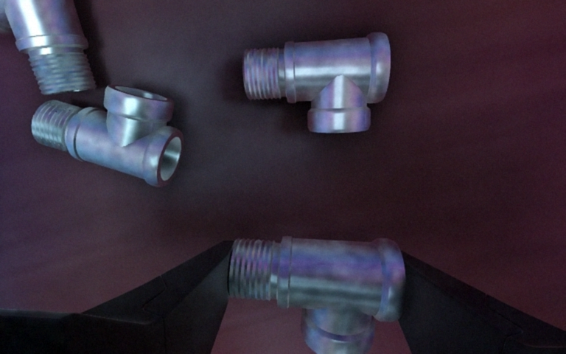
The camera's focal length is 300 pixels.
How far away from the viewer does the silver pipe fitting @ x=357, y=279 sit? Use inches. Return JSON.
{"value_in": 3.5}
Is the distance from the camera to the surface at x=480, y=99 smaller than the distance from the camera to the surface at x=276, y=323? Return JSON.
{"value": true}
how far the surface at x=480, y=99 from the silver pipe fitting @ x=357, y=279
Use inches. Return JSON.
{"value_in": 4.0}
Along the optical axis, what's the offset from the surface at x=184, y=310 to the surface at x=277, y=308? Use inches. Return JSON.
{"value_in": 3.9}
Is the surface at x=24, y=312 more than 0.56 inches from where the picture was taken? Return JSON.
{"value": true}
